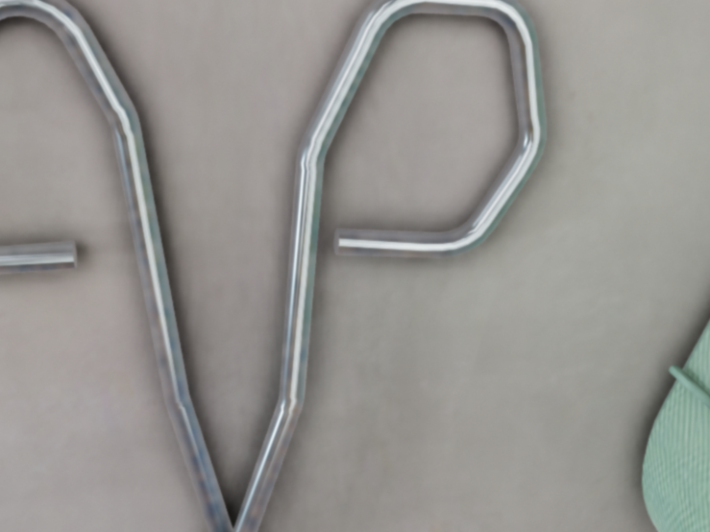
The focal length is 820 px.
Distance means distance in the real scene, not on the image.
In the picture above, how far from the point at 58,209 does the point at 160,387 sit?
0.04 m

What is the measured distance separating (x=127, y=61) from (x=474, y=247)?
0.228 feet

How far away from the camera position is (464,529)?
0.615 feet

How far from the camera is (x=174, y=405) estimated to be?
153mm

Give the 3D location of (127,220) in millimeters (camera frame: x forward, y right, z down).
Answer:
(143, -40, -8)

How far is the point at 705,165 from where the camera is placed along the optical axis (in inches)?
6.39

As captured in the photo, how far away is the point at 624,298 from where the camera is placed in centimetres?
17.1

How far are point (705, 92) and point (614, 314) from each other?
4.7 cm

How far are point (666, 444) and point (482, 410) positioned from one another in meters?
0.04

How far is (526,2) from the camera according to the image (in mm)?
142

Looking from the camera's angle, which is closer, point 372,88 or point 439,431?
point 372,88

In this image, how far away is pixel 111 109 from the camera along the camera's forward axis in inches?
5.10

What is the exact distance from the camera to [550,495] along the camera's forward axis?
0.618 feet

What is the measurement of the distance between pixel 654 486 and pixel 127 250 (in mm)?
120

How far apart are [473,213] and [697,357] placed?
0.190ft

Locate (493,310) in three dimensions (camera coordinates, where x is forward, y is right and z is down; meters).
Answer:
(0.166, 0.027, 0.009)

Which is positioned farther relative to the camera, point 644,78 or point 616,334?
point 616,334

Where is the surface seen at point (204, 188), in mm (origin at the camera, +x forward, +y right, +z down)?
(143, -26, -14)

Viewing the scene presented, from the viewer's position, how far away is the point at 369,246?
0.15 metres

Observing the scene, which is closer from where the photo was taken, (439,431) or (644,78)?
(644,78)

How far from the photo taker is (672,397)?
176mm
